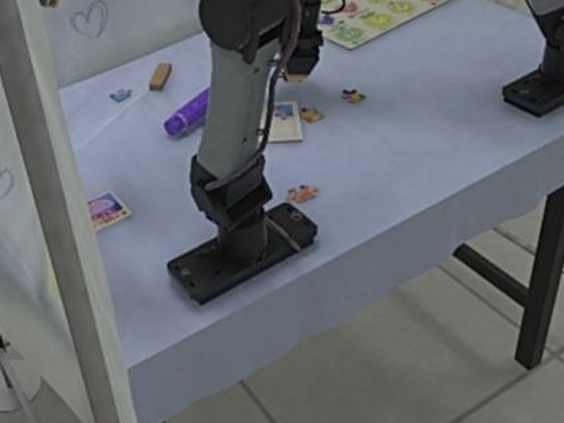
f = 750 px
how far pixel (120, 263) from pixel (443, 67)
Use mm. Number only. 682
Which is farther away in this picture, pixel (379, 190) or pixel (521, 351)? pixel (521, 351)
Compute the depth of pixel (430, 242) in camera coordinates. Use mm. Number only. 1139
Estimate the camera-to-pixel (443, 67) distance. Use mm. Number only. 1364
